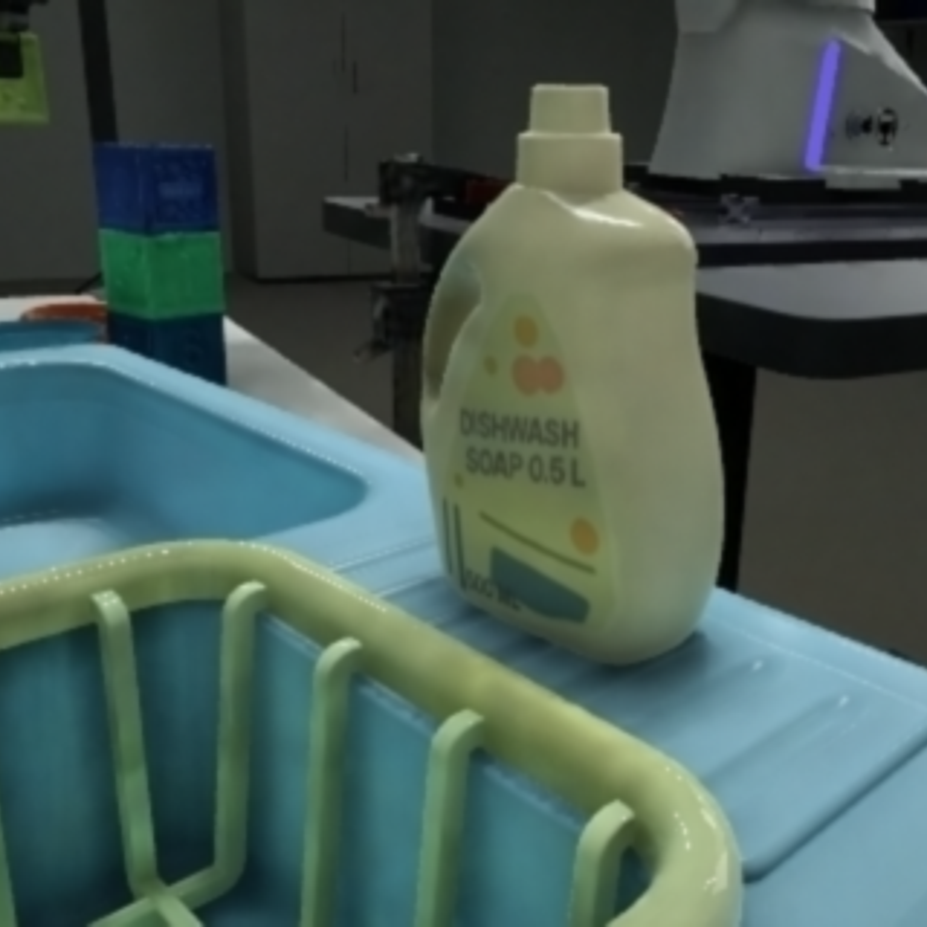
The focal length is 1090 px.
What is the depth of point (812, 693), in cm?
17.6
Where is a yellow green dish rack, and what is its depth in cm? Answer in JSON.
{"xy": [688, 844], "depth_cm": 12.7}
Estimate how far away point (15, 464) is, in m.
0.389
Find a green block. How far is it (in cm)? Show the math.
Location: (192, 288)
Edge pixels: (104, 276), (222, 268)
Size in pixels = sqrt((222 - 104)^2 + (276 - 268)^2) = 118 px
True size ≈ 7.5 cm
Distance = focal length * true size / size in pixels = 1090 * 7.5 / 118 = 69.3 cm
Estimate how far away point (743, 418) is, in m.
0.766
